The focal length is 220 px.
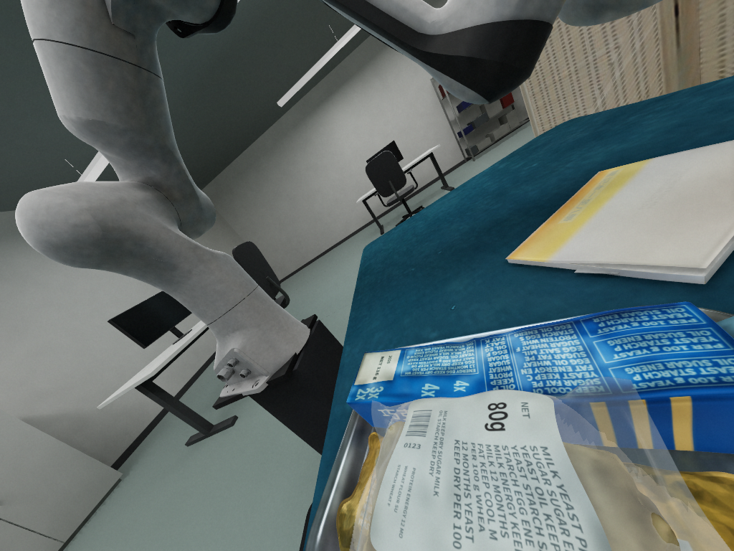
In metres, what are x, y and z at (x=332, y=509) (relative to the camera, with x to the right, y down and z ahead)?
(-0.025, 0.169, 0.161)

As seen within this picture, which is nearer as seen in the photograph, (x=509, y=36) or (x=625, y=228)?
(x=509, y=36)

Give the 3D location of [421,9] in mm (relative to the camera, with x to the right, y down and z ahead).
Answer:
(49, -238, 199)

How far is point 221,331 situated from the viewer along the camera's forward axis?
0.385m

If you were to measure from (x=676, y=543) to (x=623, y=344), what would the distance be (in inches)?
3.06

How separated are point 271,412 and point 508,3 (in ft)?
2.113

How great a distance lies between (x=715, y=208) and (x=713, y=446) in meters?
0.198

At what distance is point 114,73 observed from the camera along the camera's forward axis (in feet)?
0.859

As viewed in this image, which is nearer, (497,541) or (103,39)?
(497,541)

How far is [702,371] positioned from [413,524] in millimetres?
133

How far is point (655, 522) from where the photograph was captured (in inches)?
2.62

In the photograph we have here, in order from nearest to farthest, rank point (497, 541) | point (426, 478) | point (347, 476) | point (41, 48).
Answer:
point (497, 541)
point (426, 478)
point (347, 476)
point (41, 48)

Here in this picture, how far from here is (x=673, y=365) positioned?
9.8 cm

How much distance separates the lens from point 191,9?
0.907 ft

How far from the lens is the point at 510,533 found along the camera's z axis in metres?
0.069

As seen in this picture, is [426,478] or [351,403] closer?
[426,478]

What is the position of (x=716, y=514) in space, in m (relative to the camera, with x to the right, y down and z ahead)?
(0.127, 0.087, 0.081)

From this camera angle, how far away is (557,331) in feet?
0.453

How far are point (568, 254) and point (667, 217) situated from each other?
7.3 cm

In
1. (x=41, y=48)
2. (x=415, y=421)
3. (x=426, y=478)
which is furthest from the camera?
(x=41, y=48)

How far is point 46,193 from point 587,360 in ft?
1.656

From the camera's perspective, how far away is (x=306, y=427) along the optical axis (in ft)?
1.536

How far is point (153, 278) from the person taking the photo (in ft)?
1.080
